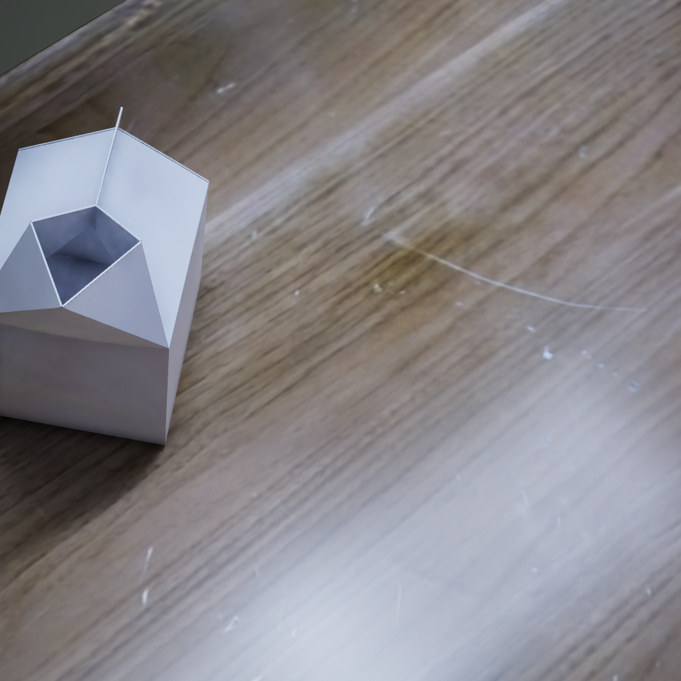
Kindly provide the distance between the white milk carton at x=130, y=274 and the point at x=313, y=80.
roughly 222 millimeters
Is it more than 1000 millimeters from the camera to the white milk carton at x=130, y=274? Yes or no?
no
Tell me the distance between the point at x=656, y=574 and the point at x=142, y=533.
roughly 202 millimeters
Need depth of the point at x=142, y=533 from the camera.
roughly 949 millimeters
